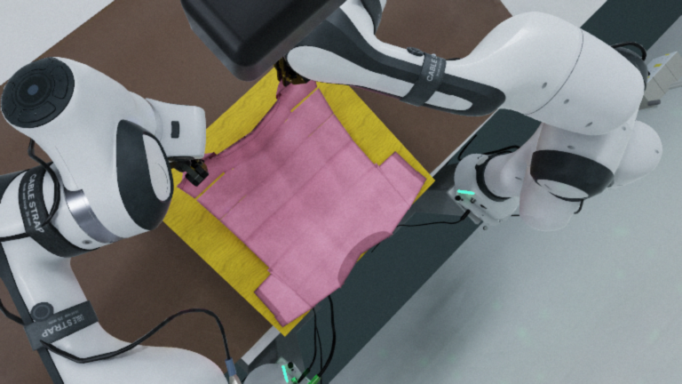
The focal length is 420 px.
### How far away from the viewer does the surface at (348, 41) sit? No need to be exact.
0.40 m

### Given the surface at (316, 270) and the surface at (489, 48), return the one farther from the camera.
the surface at (316, 270)

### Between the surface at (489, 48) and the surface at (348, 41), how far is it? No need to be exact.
0.16 m

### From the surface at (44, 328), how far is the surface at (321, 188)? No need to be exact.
0.60 m

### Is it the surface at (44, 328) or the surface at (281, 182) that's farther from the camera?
the surface at (281, 182)

